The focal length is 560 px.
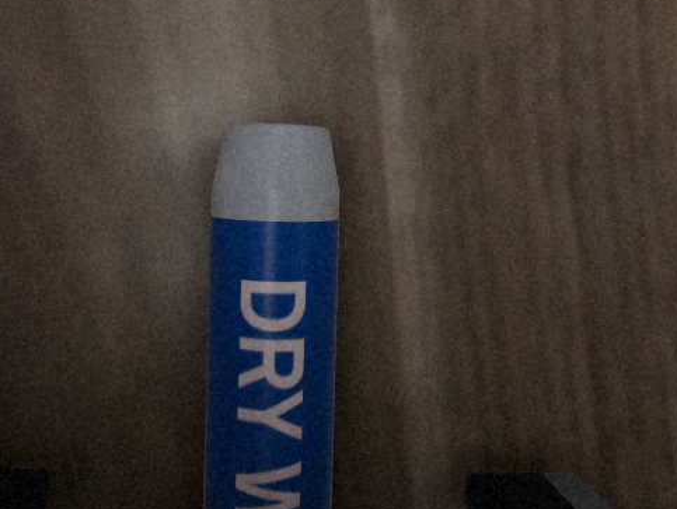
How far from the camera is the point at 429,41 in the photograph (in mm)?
90

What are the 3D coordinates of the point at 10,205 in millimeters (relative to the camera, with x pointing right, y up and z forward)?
(-53, 8, 86)

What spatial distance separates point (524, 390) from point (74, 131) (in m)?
0.09

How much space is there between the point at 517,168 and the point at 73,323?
0.252 ft

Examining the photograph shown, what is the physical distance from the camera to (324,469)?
8.2 centimetres

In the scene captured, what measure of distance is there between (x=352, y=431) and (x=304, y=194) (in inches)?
1.75

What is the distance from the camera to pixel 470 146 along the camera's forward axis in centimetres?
9.3

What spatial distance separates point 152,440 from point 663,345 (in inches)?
3.37

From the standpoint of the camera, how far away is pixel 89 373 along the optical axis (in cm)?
9.1

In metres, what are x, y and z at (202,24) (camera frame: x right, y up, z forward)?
(-0.022, 0.037, 0.085)

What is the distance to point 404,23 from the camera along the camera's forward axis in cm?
8.9

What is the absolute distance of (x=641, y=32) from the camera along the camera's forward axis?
93 mm

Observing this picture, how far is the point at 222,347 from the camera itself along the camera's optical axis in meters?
0.08

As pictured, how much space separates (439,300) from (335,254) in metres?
0.03

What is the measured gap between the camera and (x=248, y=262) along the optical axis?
0.07m

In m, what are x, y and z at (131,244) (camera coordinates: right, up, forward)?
(-0.034, 0.002, 0.089)

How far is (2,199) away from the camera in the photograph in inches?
3.36

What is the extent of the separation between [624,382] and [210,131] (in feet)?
0.26
